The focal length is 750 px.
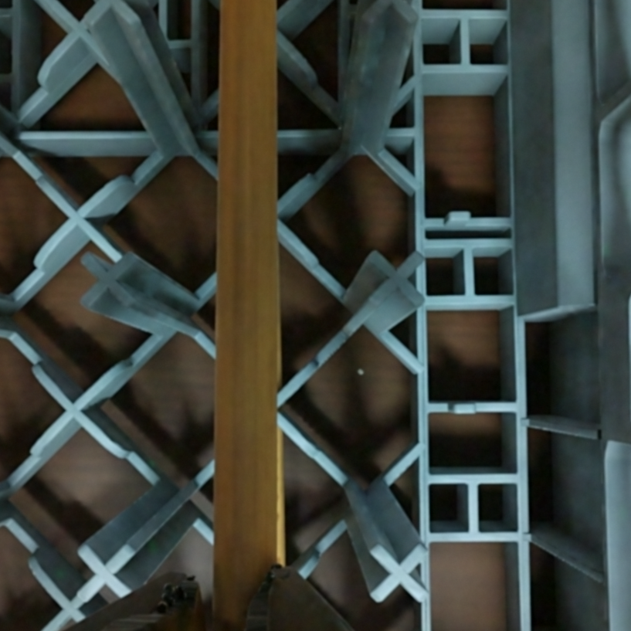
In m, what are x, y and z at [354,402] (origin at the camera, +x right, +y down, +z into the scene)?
(0.012, 0.027, 0.229)

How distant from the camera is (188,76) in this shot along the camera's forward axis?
0.779ft

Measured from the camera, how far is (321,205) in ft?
0.77

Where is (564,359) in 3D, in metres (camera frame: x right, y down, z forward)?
(0.071, 0.013, 0.215)

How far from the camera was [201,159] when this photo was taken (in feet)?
0.71

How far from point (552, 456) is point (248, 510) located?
0.528ft

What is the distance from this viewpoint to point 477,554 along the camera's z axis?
22.6 cm

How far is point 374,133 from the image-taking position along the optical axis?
20.4cm

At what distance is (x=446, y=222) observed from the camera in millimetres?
212

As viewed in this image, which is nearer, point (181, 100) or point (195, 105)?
point (181, 100)

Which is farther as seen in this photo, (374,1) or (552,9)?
(552,9)

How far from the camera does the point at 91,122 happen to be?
23.6 cm

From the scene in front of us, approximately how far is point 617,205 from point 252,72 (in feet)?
0.35

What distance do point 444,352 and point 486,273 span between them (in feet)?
0.09

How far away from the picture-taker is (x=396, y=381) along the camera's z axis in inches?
9.06

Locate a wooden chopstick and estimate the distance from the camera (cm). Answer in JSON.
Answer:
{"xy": [248, 536], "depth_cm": 8.8}

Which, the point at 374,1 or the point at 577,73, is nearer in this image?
the point at 374,1

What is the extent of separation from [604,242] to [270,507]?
0.11 m
